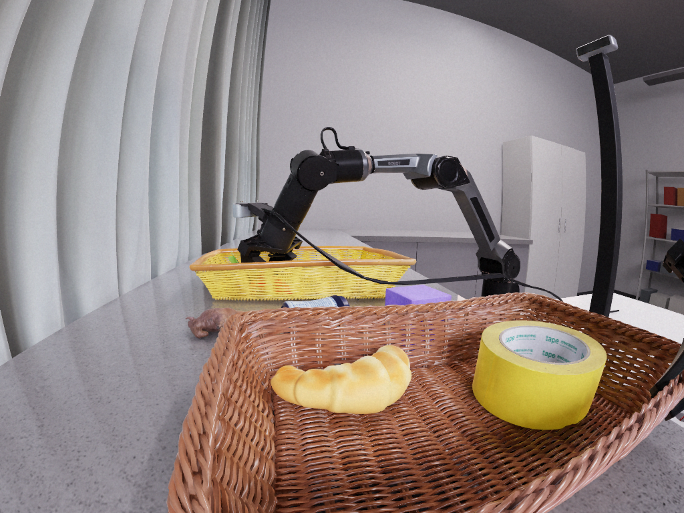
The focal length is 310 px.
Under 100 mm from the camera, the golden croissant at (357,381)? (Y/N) N
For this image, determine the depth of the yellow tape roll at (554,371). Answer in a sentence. The yellow tape roll at (554,371) sits 160 mm from the camera.
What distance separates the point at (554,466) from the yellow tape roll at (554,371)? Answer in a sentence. Measured point to point, the point at (554,466) and the yellow tape roll at (554,371) are 64 mm apart.
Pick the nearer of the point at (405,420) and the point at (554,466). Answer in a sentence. Comparing the point at (405,420) with the point at (554,466), the nearer to the camera is the point at (554,466).
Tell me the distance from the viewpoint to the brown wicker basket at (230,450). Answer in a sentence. Along the camera's viewing axis, the brown wicker basket at (230,450) is 121 mm out.
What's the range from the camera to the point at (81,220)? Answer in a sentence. The distance between the lens and the point at (81,220) is 371 mm.
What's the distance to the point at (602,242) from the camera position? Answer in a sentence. The distance between the camera and the point at (602,242) comes out to 389 mm.
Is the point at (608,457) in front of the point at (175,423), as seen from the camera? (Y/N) Y
